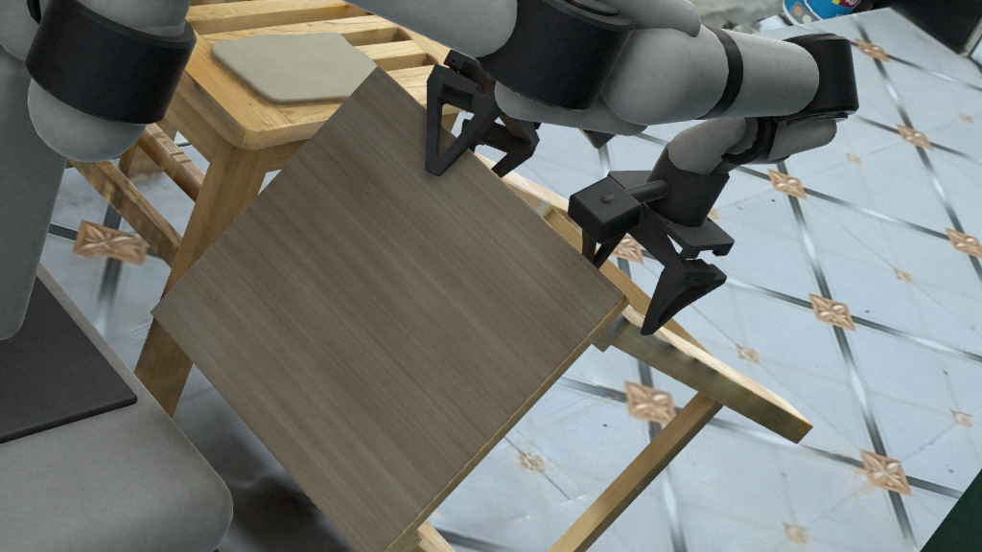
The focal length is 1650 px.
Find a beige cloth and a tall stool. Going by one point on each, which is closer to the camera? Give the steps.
Beige cloth: at (324, 69), depth ≈ 163.4 cm
Tall stool: at (467, 287), depth ≈ 132.0 cm
Compare the depths: 132.0 < 163.4
Answer: tall stool
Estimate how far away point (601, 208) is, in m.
1.253
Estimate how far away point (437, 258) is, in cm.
133.7
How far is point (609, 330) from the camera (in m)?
1.317
